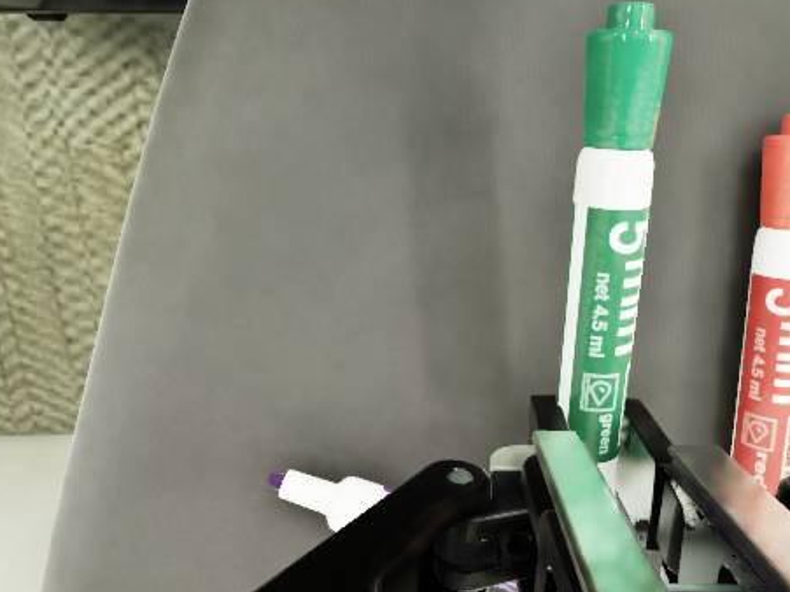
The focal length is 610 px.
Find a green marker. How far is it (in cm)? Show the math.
Position in the image: (596, 317)
Edge pixels: (564, 314), (635, 322)
Apparent size = √((635 − 564)² + (322 − 314)²) = 71 px
Physical size ≈ 1.7 cm
Depth = focal length × physical size ÷ apparent size = 610 × 1.7 ÷ 71 = 14.6 cm
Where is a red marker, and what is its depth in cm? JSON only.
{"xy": [778, 261], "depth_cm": 16.4}
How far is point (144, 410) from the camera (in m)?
0.21
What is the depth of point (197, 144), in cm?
18.8
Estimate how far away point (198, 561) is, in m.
0.21
